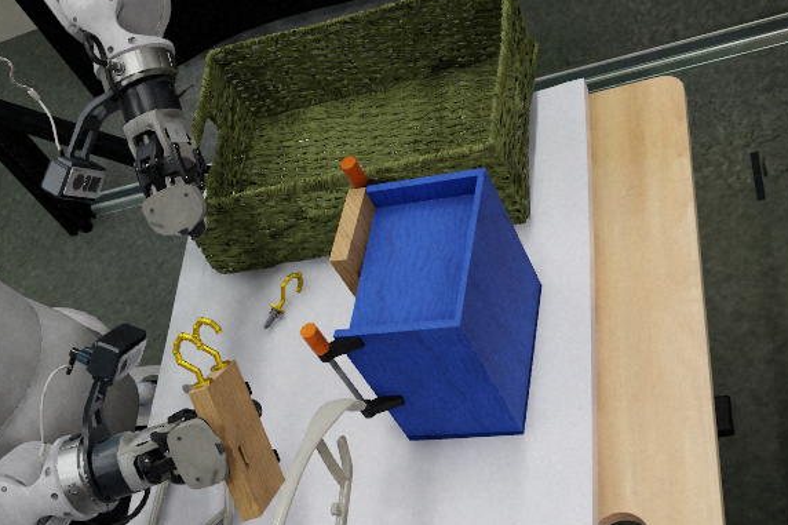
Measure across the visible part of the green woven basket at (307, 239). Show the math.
True span ≈ 38.6 cm
Edges: (216, 148), (533, 92)
Apparent span = sqrt((533 - 216)^2 + (148 - 92)^2) = 322 px
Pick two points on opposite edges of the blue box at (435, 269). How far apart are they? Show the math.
True span ≈ 25.5 cm
Edges: (415, 440), (447, 173)
Apparent span = sqrt((447 - 415)^2 + (440 - 173)^2) = 269 px
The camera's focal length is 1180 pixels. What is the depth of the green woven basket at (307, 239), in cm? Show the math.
Distance from the camera = focal length * true span / apparent span = 1180 * 38.6 / 322 = 141.5 cm
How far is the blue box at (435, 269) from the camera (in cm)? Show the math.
Distance from the camera = focal length * true span / apparent span = 1180 * 25.5 / 269 = 111.9 cm
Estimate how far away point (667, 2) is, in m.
2.221
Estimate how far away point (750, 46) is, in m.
2.046
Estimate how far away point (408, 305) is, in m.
1.022
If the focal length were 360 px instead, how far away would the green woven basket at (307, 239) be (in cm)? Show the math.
Distance from the camera = focal length * true span / apparent span = 360 * 38.6 / 322 = 43.2 cm
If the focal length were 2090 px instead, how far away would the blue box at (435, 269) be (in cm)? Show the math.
Distance from the camera = focal length * true span / apparent span = 2090 * 25.5 / 269 = 198.1 cm
